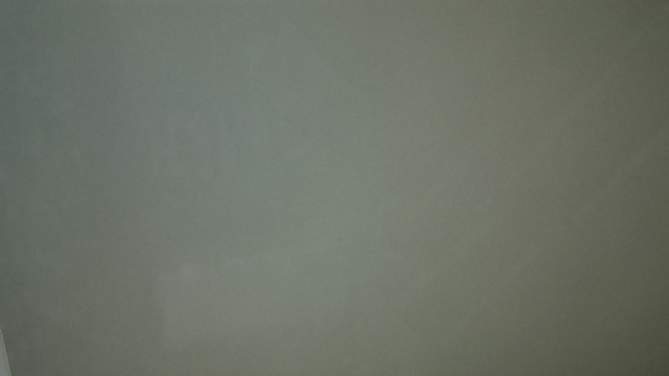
viewer distance to point <58, 283> = 269 mm
point <145, 77> depth from viewpoint = 257 mm
depth reading for point <450, 245> = 286 mm
distance camera to point <350, 322> = 287 mm
point <22, 47> depth value = 250 mm
distance point <58, 283> to point <350, 322> = 57 mm
